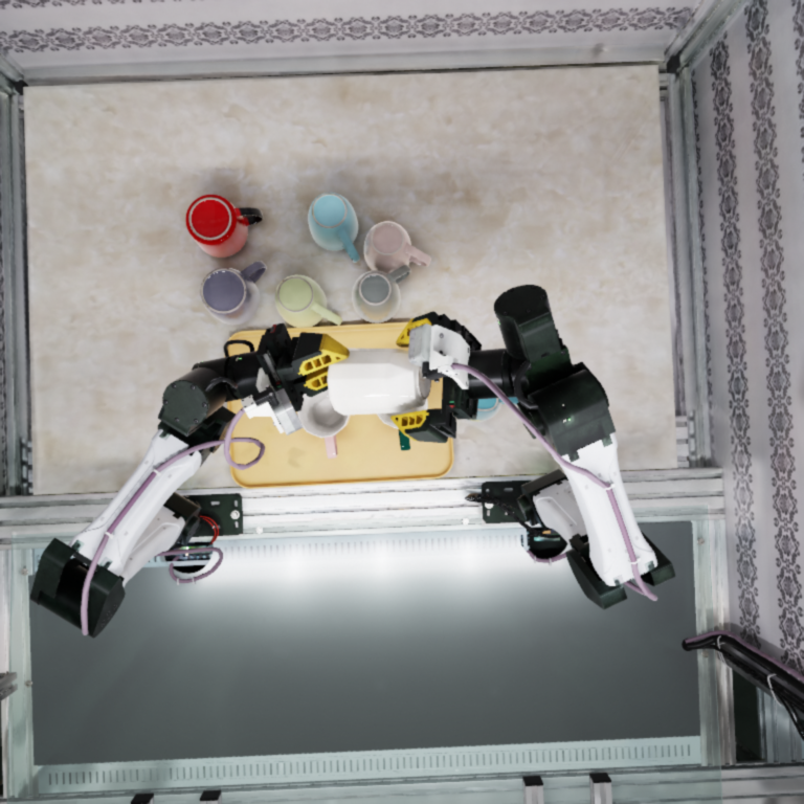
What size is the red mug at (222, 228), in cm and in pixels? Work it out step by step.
Real size ~ 10.7 cm
Opposite edges: (186, 216), (246, 236)
Apparent size = sqrt((246 - 186)**2 + (236 - 216)**2) = 63 px
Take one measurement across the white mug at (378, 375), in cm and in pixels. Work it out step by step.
Real size ~ 7.9 cm
Opposite edges: (377, 348), (380, 413)
Apparent size = sqrt((380 - 377)**2 + (413 - 348)**2) = 65 px
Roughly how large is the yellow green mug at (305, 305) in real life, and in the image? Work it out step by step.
Real size ~ 7.9 cm
Opposite edges: (285, 320), (324, 293)
Apparent size = sqrt((324 - 285)**2 + (320 - 293)**2) = 47 px
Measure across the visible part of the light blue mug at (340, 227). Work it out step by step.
Real size ~ 8.1 cm
Opposite edges: (310, 229), (357, 226)
Apparent size = sqrt((357 - 310)**2 + (229 - 226)**2) = 47 px
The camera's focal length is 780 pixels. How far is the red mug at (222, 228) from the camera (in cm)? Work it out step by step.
Depth = focal length * real size / apparent size = 780 * 10.7 / 63 = 132.5 cm
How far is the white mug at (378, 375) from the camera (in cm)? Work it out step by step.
Depth = focal length * real size / apparent size = 780 * 7.9 / 65 = 94.8 cm
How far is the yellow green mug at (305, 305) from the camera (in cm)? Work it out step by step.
Depth = focal length * real size / apparent size = 780 * 7.9 / 47 = 131.1 cm
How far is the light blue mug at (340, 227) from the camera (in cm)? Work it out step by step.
Depth = focal length * real size / apparent size = 780 * 8.1 / 47 = 134.4 cm
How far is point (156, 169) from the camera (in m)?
1.344
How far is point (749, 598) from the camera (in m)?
1.262
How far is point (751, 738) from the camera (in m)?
2.102
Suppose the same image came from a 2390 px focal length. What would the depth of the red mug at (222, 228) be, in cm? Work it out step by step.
Depth = focal length * real size / apparent size = 2390 * 10.7 / 63 = 405.9 cm
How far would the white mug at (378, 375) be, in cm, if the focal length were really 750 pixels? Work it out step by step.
Depth = focal length * real size / apparent size = 750 * 7.9 / 65 = 91.2 cm
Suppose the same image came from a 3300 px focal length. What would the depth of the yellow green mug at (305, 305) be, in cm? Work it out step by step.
Depth = focal length * real size / apparent size = 3300 * 7.9 / 47 = 554.7 cm
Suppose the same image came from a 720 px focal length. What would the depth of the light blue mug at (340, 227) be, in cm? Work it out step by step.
Depth = focal length * real size / apparent size = 720 * 8.1 / 47 = 124.1 cm
